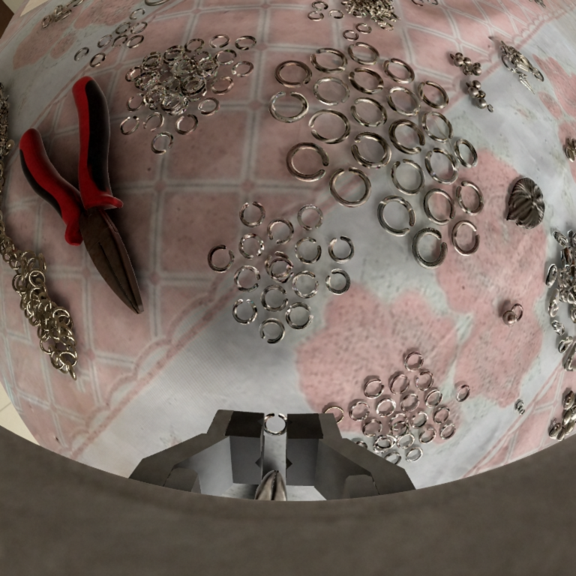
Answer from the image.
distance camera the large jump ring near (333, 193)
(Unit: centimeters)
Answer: 9.8
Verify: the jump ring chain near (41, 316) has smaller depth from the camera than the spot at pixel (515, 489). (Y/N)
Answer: N.
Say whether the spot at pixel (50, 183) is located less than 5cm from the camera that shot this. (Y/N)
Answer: N.
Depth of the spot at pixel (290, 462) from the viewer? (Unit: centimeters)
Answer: 6.9
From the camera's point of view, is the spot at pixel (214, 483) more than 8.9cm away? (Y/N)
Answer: N.
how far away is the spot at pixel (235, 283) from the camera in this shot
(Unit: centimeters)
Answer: 10.0
